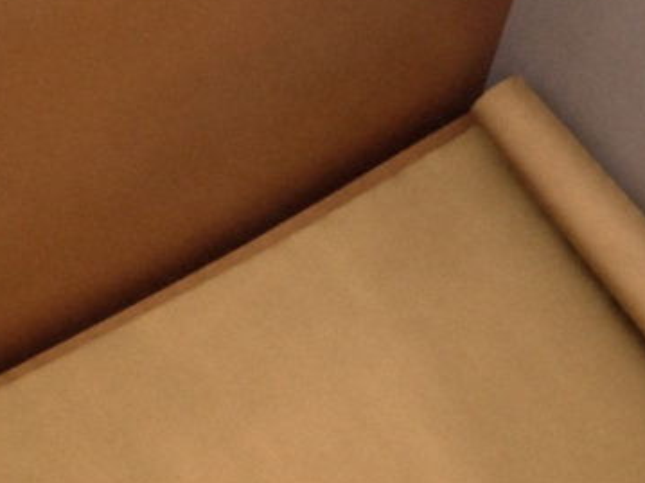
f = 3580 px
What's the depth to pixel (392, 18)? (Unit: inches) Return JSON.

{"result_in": 13.7}

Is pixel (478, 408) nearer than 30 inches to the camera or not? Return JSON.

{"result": true}

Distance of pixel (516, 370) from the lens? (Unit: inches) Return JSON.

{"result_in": 14.0}

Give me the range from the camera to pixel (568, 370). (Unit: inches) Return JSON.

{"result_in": 14.0}

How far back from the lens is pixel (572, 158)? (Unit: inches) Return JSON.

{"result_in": 14.2}

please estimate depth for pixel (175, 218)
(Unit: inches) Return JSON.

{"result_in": 13.7}

